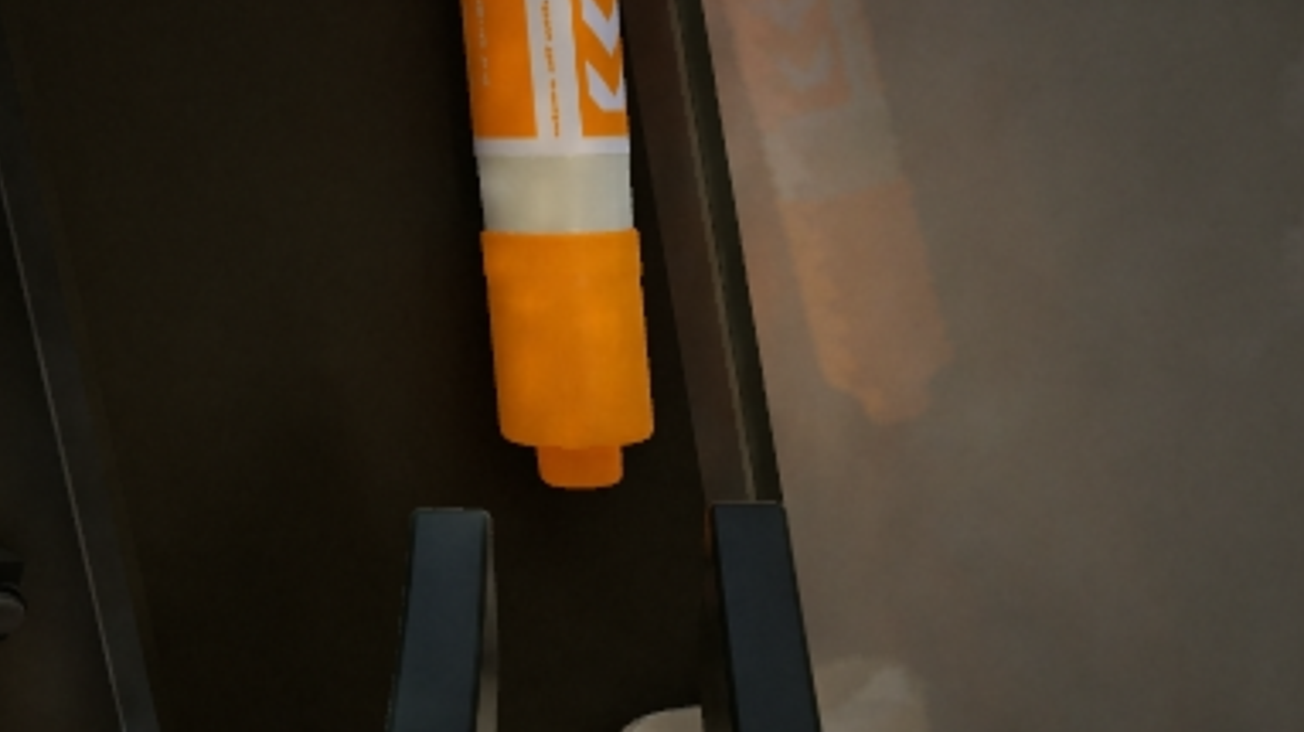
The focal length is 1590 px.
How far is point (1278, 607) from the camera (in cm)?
12.5
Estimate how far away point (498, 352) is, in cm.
18.4
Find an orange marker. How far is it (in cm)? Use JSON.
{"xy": [539, 42], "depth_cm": 17.7}
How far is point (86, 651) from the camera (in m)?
1.043
